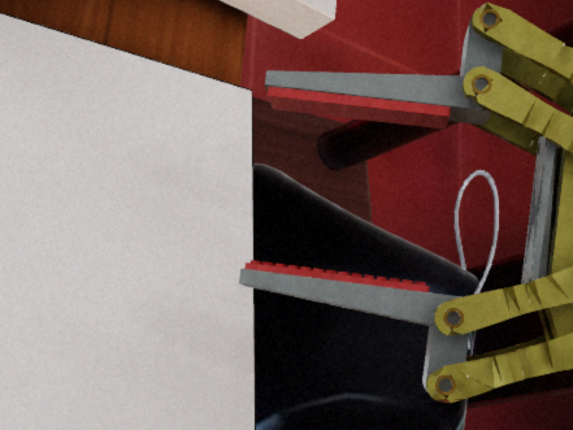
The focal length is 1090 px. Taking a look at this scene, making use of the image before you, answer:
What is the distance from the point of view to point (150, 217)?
0.406 m

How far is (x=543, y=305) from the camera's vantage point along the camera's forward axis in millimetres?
316

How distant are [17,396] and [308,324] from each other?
343 mm

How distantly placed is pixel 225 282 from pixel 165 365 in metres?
0.044

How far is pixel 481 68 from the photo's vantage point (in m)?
0.325

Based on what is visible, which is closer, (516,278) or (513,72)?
(513,72)

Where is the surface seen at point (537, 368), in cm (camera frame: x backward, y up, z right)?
(-31.4, -4.4, 7.3)

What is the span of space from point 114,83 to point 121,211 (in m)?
0.050

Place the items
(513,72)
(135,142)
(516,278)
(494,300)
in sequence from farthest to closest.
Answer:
(516,278) > (135,142) > (513,72) > (494,300)

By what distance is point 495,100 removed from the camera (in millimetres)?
323

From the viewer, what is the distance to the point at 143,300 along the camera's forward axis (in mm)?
394

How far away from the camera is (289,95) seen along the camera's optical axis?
33.4 cm

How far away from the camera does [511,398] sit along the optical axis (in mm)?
760

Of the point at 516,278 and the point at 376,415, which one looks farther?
the point at 516,278

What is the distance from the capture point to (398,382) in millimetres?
660

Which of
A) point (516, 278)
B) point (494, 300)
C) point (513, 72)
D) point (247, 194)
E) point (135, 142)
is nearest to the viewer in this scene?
point (494, 300)

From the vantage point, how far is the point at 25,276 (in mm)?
368

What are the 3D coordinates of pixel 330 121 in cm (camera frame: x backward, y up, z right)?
(-93.1, 8.0, 3.8)

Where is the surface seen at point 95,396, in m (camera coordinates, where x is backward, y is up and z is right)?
(-0.372, -0.063, -0.066)

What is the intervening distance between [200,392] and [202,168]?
8.8 centimetres

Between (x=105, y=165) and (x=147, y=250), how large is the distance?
3.4cm

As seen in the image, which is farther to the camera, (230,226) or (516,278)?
(516,278)

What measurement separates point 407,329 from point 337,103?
361 mm
